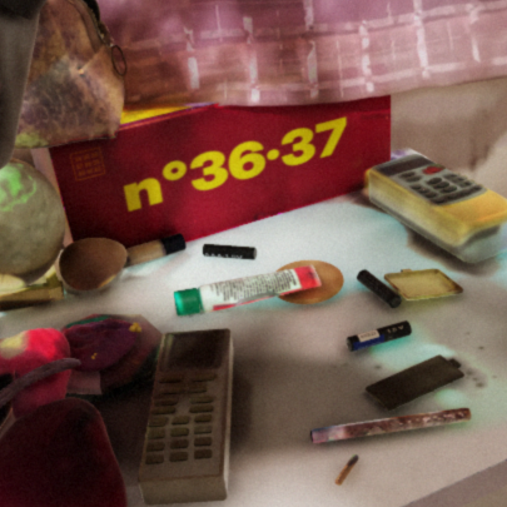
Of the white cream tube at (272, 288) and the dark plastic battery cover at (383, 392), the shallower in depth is the dark plastic battery cover.
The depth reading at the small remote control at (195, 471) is thirty-eight centimetres.
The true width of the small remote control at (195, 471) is five centimetres.
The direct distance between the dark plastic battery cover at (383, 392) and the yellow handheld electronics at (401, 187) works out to twenty-three centimetres.
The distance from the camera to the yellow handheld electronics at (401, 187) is sixty-one centimetres.
